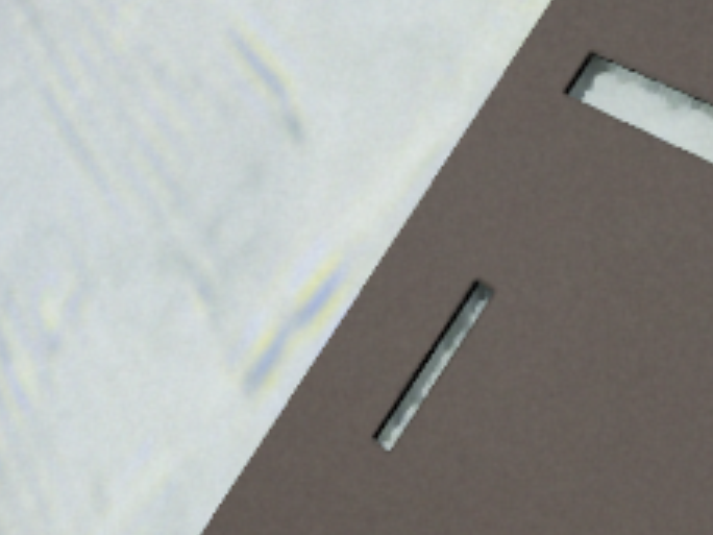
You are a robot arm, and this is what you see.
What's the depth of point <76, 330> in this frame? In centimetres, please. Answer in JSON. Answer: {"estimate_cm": 35.9}
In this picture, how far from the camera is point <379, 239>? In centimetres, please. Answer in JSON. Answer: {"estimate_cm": 30.3}
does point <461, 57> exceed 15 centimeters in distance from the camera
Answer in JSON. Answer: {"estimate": true}
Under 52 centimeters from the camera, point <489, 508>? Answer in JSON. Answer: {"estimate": true}
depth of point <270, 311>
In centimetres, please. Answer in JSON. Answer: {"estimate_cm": 31.5}
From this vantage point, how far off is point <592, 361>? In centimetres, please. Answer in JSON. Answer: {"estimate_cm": 25.0}
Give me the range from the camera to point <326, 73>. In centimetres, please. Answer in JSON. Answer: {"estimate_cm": 33.8}
